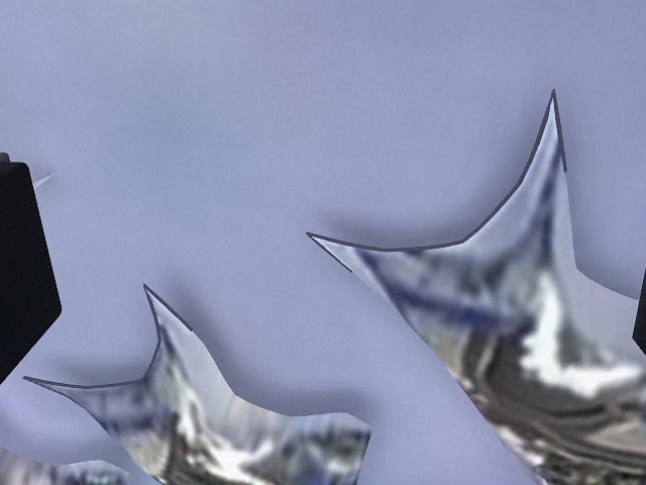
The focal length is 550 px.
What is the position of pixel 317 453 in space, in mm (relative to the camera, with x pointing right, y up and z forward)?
(-2, -60, 157)

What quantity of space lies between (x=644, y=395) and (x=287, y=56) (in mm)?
113

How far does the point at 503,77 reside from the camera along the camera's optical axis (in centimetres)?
11.9

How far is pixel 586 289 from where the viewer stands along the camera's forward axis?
12.4 cm

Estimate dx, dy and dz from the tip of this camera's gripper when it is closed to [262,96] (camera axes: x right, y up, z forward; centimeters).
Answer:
(-1.7, 3.5, 5.4)

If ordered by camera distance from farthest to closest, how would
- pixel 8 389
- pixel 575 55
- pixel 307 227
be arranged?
1. pixel 8 389
2. pixel 307 227
3. pixel 575 55

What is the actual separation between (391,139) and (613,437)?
8.8 cm

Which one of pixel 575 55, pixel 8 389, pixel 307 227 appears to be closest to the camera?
pixel 575 55

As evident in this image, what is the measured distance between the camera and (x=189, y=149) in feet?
0.449

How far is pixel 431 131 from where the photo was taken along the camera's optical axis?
0.417 feet

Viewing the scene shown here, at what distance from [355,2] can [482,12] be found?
0.026 m

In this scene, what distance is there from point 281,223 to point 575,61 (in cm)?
7.7

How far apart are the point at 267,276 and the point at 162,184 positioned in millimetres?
36

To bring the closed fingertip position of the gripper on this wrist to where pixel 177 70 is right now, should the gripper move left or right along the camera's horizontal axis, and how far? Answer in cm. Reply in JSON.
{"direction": "left", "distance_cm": 3.6}

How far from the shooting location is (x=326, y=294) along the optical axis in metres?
0.152

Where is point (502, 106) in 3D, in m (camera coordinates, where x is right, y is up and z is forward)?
(0.040, 0.030, 0.122)

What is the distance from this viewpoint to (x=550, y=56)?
0.381 feet

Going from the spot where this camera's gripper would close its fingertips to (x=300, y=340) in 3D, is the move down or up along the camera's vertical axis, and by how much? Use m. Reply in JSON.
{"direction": "down", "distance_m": 0.027}

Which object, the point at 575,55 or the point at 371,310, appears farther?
the point at 371,310

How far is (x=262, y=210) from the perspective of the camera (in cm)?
14.2

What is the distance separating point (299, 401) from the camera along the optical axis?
0.171 metres

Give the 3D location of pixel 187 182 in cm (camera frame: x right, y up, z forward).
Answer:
(-3.4, 1.5, 14.1)

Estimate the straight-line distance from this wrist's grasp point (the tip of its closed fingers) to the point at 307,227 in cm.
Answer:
6.9

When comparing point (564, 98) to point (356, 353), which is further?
point (356, 353)

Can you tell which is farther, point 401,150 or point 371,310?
point 371,310

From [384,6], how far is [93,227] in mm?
94

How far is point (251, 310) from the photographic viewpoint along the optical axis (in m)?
0.157
